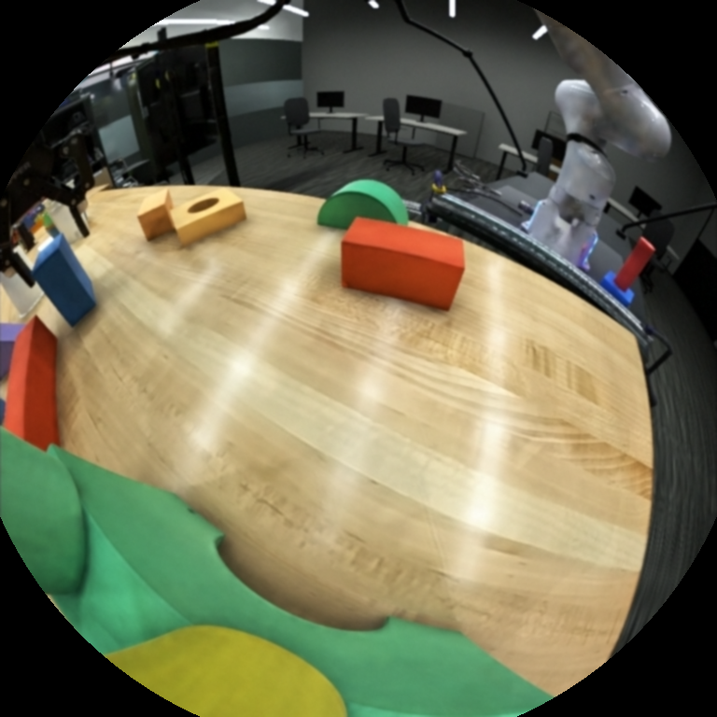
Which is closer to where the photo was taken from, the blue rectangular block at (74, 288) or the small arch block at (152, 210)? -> The blue rectangular block.
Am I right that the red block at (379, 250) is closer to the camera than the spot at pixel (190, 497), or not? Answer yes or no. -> No.
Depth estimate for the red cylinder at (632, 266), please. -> 30.1 centimeters.
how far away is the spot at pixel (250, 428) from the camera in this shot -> 12.5 centimeters.
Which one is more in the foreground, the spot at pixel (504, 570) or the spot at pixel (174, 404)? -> The spot at pixel (504, 570).
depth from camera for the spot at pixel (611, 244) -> 59.9 centimeters.
